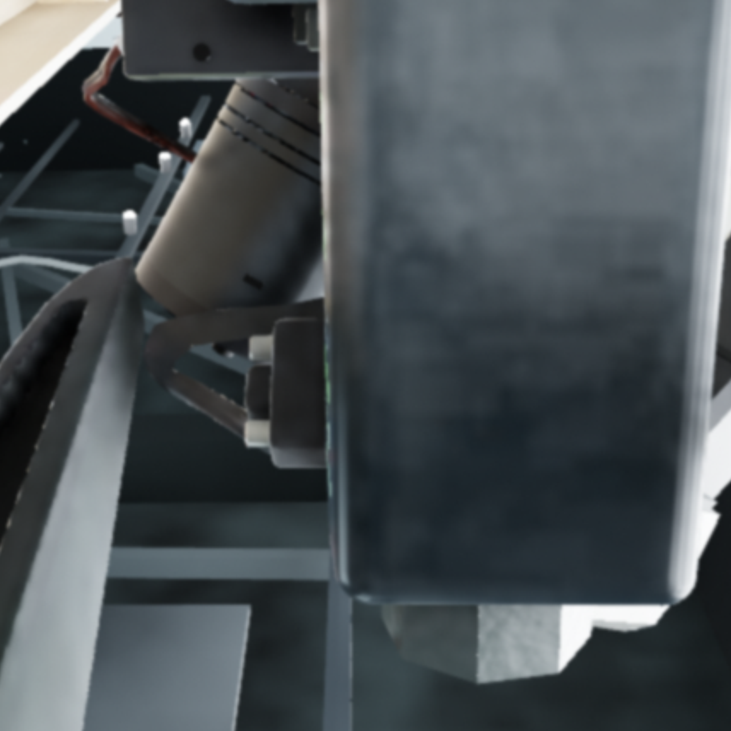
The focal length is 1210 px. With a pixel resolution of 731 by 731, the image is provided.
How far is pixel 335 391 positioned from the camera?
0.107 m

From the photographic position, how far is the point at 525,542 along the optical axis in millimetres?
110

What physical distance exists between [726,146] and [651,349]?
18mm

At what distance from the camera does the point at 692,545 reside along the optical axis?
0.363ft

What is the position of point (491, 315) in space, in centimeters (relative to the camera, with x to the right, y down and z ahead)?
(1.1, -0.4, 10.3)

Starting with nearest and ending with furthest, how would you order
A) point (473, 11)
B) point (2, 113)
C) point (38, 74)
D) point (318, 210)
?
point (473, 11)
point (318, 210)
point (2, 113)
point (38, 74)

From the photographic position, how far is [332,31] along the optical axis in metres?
0.097

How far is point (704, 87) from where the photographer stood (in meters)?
0.096

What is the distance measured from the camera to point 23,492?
0.304ft

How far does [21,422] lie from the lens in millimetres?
106

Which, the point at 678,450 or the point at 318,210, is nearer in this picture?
the point at 678,450

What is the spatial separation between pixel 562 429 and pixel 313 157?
0.172 meters

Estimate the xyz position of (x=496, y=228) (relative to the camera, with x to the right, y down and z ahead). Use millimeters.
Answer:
(11, -11, 100)

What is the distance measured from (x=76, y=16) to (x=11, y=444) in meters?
1.779

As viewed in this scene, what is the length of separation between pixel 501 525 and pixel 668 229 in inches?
1.17

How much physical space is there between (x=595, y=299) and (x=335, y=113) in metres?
0.027

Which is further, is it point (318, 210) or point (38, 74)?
point (38, 74)

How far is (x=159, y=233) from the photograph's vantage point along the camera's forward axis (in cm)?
28.9

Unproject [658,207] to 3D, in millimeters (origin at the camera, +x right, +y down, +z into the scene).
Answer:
(24, -13, 100)

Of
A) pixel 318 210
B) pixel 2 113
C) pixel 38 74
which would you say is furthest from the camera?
pixel 38 74

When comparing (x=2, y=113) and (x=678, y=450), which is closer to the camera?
(x=678, y=450)

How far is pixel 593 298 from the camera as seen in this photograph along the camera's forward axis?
0.102 m
